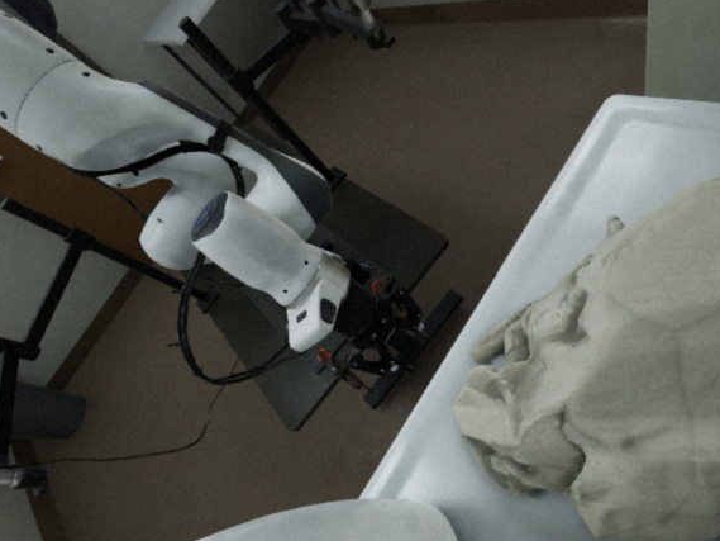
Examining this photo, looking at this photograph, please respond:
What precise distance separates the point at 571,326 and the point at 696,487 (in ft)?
0.379

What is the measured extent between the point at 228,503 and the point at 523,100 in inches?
97.27

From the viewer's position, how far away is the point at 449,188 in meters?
2.056

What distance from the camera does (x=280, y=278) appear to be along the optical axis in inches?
19.51

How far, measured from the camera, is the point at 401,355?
164.3 cm

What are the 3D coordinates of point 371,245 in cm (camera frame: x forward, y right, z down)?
(108.1, 4.7, -5.6)

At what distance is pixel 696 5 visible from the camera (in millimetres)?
402

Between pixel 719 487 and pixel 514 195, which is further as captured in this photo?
pixel 514 195

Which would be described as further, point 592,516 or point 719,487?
point 592,516

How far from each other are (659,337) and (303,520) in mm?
222

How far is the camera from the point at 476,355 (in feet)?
1.194

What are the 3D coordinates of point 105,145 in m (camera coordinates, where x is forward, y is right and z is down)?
(0.516, -0.270, -0.130)

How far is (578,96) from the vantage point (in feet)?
6.121

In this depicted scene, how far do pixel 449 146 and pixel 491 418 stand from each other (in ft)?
6.841

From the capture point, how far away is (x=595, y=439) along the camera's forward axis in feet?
0.722

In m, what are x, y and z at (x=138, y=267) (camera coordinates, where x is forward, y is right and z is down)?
(1.215, -0.583, 0.011)

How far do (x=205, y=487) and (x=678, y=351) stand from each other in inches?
91.43

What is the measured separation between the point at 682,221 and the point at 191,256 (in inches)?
29.47

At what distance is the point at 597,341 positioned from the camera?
0.222 m

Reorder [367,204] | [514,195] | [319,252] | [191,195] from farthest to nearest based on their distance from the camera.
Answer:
[514,195], [367,204], [191,195], [319,252]

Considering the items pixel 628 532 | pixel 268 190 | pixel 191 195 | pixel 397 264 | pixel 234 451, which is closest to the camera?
pixel 628 532

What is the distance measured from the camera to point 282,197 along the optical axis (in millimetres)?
560

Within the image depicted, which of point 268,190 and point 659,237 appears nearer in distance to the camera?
point 659,237
